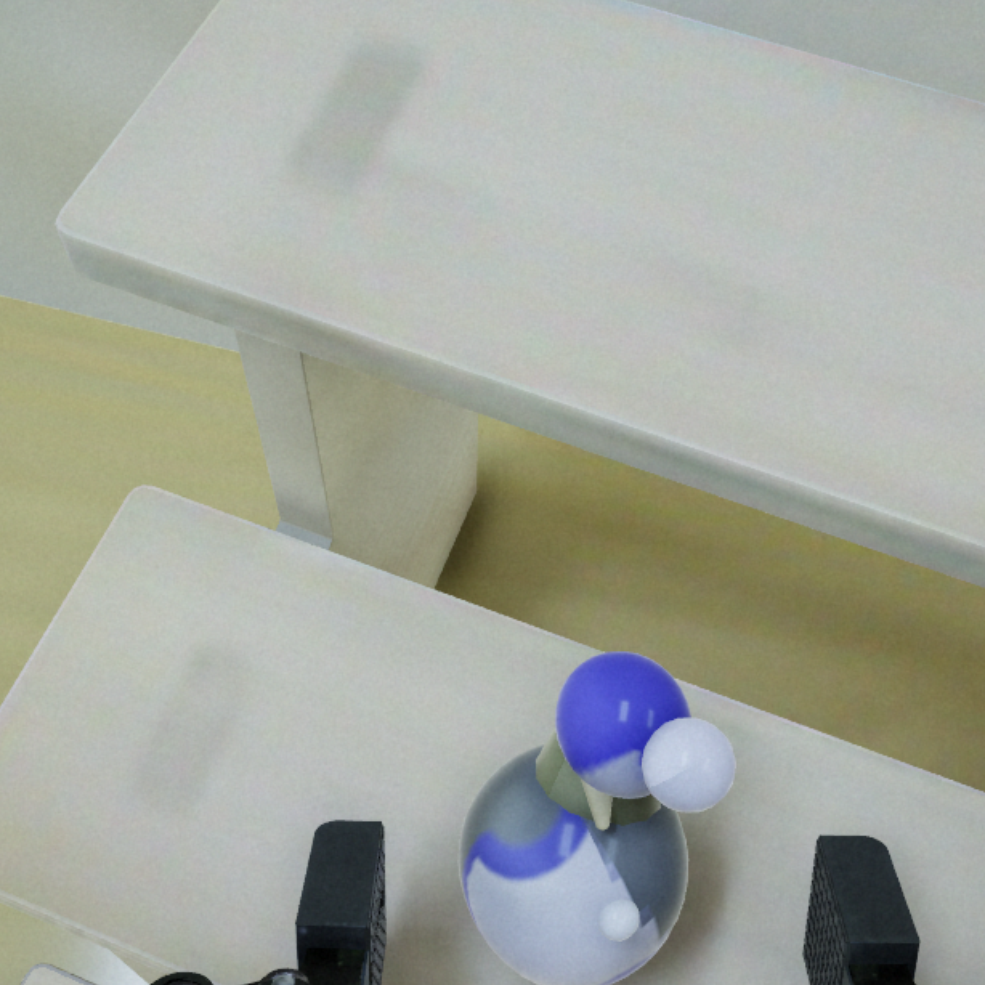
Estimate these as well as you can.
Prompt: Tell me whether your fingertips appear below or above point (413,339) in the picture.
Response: Below

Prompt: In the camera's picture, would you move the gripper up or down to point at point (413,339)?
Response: Up

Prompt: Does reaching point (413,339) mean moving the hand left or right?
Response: Left

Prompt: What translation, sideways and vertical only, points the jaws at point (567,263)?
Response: Left: 4 mm / up: 67 mm

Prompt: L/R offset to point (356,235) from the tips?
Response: Left: 29 mm

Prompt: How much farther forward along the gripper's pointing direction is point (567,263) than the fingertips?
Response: 37 mm

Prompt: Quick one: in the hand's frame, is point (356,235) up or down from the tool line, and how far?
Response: Up: 69 mm

